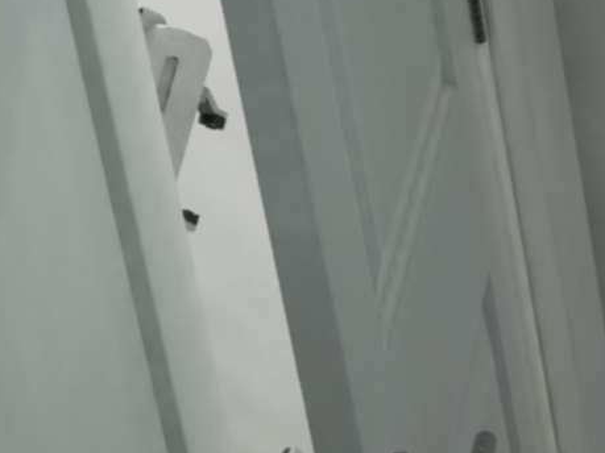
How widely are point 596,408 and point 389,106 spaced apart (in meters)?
0.897

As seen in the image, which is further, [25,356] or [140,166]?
[140,166]

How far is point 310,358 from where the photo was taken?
2.059m

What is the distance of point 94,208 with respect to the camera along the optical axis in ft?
6.248

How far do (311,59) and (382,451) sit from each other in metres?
0.297

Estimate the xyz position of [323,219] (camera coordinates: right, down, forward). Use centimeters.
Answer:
(1.4, -0.5, 203.1)

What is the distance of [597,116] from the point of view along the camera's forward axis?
121.22 inches

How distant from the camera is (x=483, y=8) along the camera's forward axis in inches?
108.86

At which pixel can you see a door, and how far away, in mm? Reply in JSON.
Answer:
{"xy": [368, 62], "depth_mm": 2251}

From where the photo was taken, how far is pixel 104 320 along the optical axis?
6.277 feet

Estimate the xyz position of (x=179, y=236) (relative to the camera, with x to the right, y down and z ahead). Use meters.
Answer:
(-0.081, 0.007, 1.999)

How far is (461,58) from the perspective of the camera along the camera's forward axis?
2678 millimetres

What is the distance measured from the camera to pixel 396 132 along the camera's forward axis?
2333 mm

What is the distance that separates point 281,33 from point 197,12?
113.4 cm

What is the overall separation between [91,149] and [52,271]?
102mm

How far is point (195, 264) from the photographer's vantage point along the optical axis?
3.223 metres
